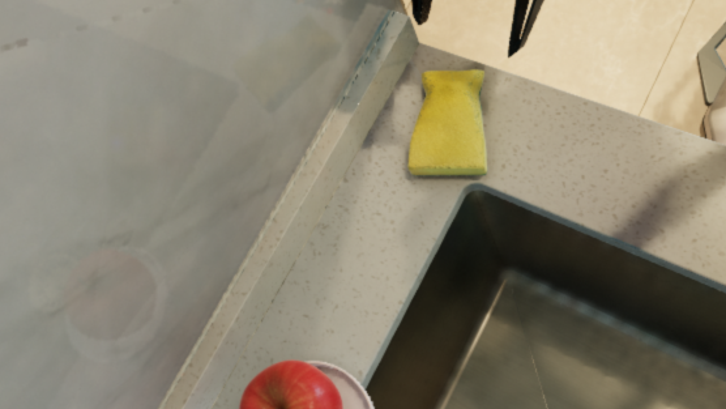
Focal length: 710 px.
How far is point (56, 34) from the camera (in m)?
0.333
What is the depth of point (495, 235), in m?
0.667
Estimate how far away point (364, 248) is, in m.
0.578
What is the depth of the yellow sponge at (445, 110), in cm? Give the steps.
Physical span ≈ 9.0 cm
Endpoints: (445, 70), (447, 174)
Span in the image = √((447 - 445)² + (174 - 70)²) = 104 px
Distance from the camera = focal length · physical span / span in the image = 710 · 9.0 / 104 = 61.4 cm
